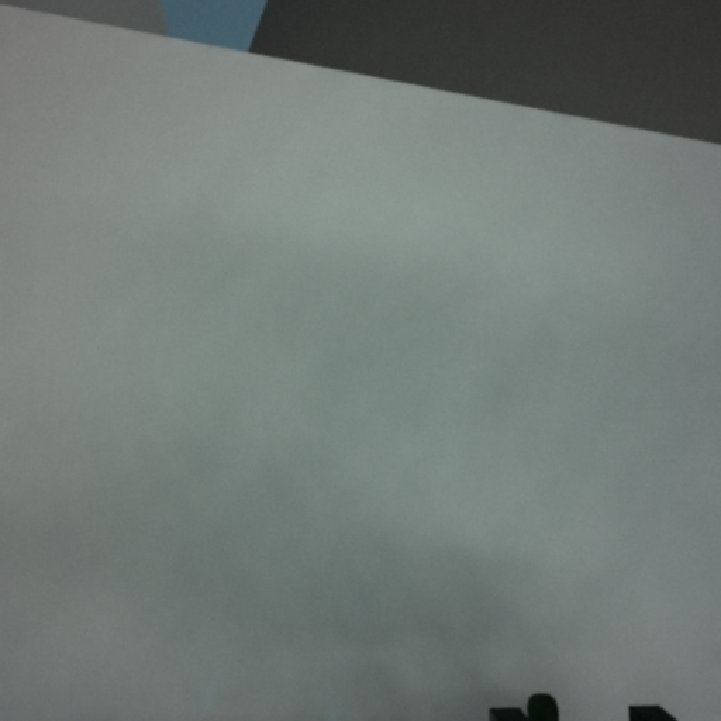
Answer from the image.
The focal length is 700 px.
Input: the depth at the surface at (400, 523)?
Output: 0.265 m
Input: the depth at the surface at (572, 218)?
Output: 0.326 m
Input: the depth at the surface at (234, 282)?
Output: 0.303 m
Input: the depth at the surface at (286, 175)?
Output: 0.328 m
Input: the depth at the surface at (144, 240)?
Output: 0.310 m
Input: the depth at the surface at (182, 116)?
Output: 0.339 m
